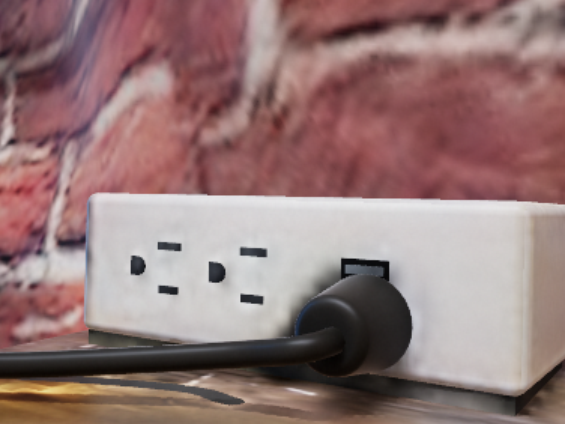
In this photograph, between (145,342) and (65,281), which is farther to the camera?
(65,281)

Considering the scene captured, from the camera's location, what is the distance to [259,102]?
0.319m

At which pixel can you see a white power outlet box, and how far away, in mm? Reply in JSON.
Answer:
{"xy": [268, 274], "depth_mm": 202}

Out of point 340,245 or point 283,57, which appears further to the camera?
point 283,57

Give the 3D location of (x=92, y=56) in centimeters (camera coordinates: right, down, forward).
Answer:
(-10.9, -8.9, 41.8)

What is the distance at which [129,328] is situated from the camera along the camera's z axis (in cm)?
22.7

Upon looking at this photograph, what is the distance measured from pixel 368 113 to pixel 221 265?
99mm

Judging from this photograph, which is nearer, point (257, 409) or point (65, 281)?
point (257, 409)

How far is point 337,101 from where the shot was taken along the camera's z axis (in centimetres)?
28.4

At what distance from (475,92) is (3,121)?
1.251 ft

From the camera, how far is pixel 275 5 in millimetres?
280

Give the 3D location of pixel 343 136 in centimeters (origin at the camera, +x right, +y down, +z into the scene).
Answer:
(2.4, -3.0, 29.5)

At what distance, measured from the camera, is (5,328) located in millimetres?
499

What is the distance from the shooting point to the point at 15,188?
0.513m

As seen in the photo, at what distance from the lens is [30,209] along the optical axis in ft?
1.641

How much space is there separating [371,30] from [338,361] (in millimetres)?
137

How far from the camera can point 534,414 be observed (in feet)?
0.566

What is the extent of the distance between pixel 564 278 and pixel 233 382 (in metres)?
0.094
